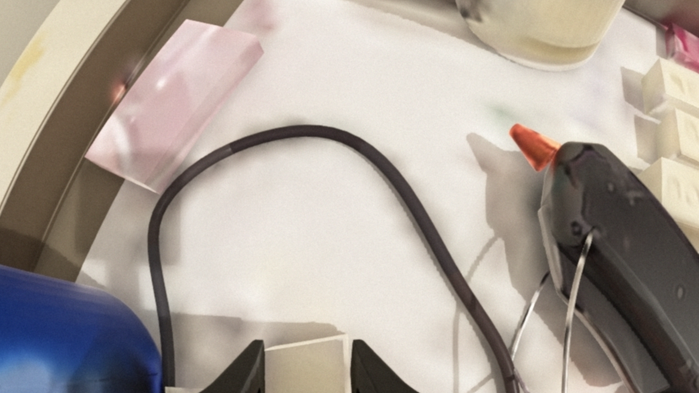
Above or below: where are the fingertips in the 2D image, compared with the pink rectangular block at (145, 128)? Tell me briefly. The fingertips appear below the pink rectangular block at (145, 128) in the 2D image.
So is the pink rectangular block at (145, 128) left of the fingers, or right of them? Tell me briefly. Left, that's it.
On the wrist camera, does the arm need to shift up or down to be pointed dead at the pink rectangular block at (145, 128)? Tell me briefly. Go up to aim at the pink rectangular block at (145, 128).
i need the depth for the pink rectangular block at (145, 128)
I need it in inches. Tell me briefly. Approximately 5.9 inches.
